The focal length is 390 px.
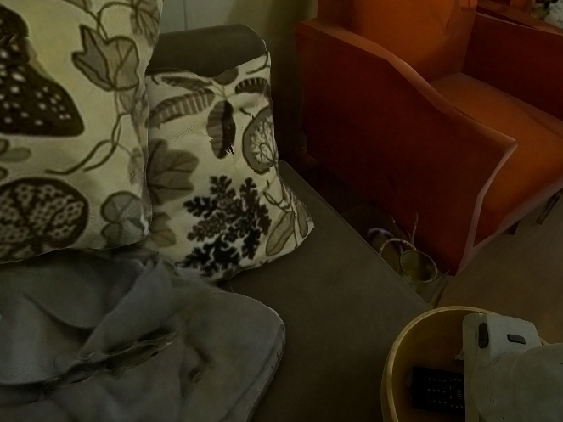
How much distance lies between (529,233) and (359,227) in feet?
2.982

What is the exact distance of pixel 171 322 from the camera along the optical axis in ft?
1.851

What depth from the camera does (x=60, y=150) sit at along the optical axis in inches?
17.17

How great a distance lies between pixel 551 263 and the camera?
1385 millimetres

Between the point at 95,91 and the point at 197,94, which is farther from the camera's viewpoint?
the point at 197,94

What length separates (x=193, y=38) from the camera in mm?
736

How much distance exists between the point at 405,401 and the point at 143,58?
2.029 feet

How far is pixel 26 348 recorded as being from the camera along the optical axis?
44.6 cm

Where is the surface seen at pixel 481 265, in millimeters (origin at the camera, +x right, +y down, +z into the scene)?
(713, 193, 1353)

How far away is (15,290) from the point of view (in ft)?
1.619

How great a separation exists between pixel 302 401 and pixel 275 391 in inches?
1.66

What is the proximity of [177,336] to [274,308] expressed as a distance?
0.199m

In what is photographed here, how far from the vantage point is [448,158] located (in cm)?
82.1

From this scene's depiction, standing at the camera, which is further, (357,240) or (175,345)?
(357,240)

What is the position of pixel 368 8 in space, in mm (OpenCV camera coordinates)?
(211, -490, 909)

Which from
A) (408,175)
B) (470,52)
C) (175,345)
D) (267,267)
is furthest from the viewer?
(470,52)

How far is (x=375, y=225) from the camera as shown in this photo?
1.016 meters
